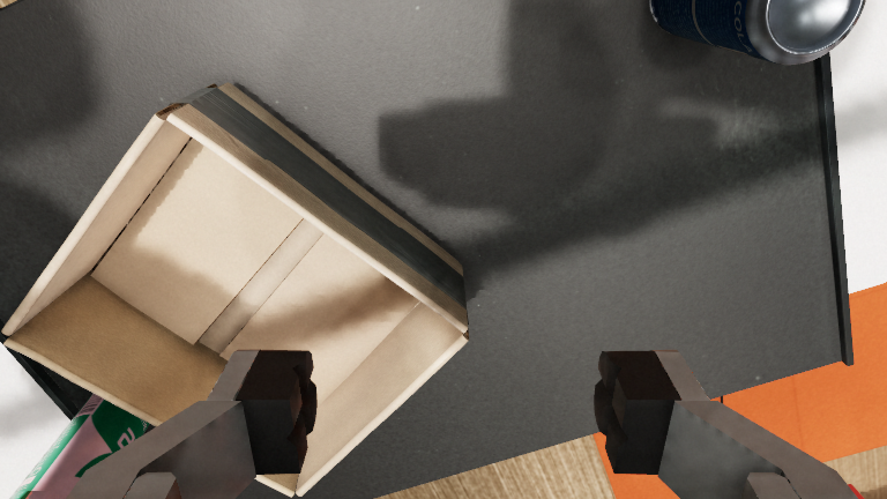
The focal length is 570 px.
**the move, not forward, that aims the claw at point (141, 34)?**
Correction is 0.197 m to the left and 0.039 m up.

**I need to know whether point (692, 181) is less than 0.3 m from the hand's fingertips. Return a boolean.**
False

**how much do we translate the arm in the plane normal to the approach direction to target point (780, 39)**
Adjust 0.146 m to the right and 0.048 m up.

